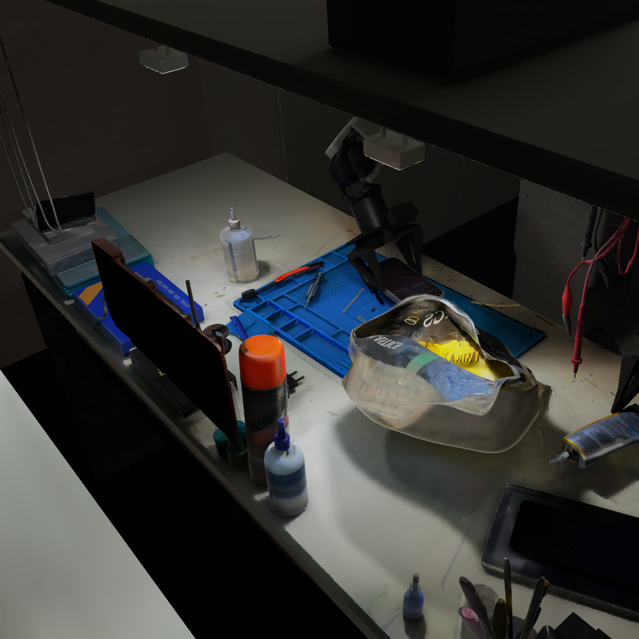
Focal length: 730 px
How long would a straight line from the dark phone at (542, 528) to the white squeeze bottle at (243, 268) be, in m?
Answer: 0.71 meters
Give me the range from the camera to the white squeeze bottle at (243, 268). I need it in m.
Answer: 1.33 meters
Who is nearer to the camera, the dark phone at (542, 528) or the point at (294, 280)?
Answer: The dark phone at (542, 528)
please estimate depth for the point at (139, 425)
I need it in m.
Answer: 2.00 meters
